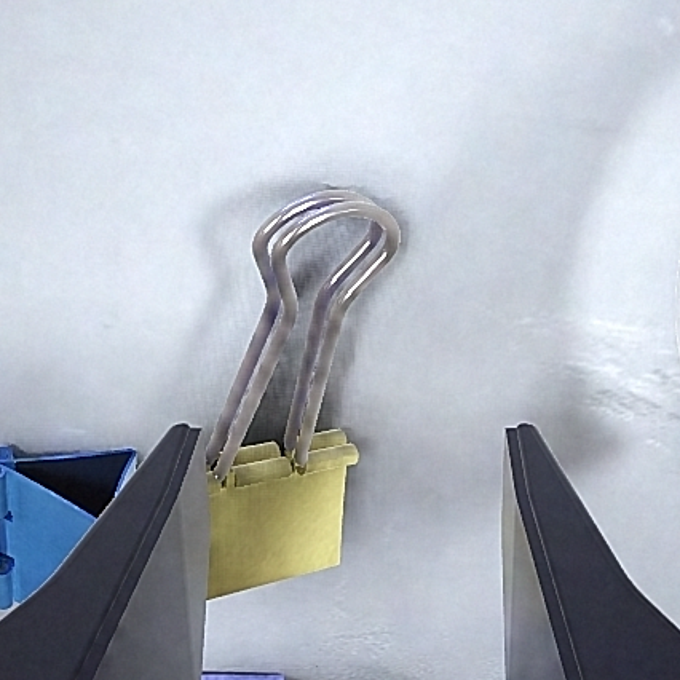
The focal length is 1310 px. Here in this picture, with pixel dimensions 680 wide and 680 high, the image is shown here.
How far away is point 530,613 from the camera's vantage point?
99mm

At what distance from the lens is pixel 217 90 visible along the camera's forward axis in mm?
120

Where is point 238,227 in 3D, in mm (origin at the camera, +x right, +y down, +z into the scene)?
(-10, -11, 131)

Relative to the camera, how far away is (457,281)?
0.450 ft

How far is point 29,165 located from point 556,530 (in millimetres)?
60

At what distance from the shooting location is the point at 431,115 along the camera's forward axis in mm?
122

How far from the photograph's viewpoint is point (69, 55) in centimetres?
11.6

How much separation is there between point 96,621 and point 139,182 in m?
0.05

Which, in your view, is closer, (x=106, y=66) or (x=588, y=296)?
(x=106, y=66)

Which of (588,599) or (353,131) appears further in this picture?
(353,131)

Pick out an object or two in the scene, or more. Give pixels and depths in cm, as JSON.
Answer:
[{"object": "yellow clip", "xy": [278, 521], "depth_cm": 14.6}, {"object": "blue clip", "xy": [43, 495], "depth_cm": 14.7}]

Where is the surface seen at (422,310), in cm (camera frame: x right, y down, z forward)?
(0.9, -0.3, 14.0)

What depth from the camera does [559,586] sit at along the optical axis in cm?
9.3

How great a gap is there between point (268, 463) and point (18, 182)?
0.128 ft

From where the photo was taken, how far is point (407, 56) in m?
0.12

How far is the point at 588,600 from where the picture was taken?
3.60 inches

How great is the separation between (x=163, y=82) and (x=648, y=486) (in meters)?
0.08
